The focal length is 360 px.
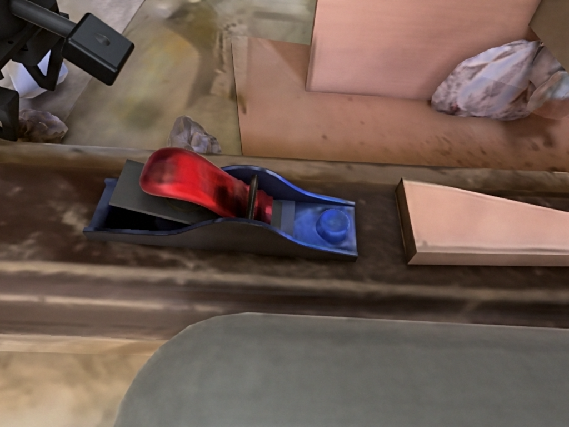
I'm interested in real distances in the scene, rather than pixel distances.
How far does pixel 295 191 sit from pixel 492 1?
290mm

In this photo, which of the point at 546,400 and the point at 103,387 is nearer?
the point at 546,400

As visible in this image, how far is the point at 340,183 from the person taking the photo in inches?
10.66

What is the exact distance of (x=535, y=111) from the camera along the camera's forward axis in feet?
1.200

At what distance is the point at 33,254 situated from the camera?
8.76 inches

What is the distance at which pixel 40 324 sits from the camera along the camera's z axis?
219mm

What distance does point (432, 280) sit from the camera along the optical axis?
231 millimetres

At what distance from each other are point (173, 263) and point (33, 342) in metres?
0.129

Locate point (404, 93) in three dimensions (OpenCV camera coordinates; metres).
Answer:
(0.144, -0.145, 0.431)

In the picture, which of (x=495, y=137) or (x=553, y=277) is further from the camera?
(x=495, y=137)

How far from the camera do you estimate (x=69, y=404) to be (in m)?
0.252

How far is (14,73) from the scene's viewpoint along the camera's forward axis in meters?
0.407

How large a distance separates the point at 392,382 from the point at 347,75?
379 mm

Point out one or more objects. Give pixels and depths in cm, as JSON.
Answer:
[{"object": "tan wooden strip", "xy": [479, 232], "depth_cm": 23.3}]

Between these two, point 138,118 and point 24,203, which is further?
point 138,118

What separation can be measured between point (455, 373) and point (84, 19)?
34.1cm

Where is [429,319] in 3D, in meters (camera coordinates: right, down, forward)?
(0.095, 0.069, 0.235)

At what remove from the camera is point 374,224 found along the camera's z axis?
0.827 ft
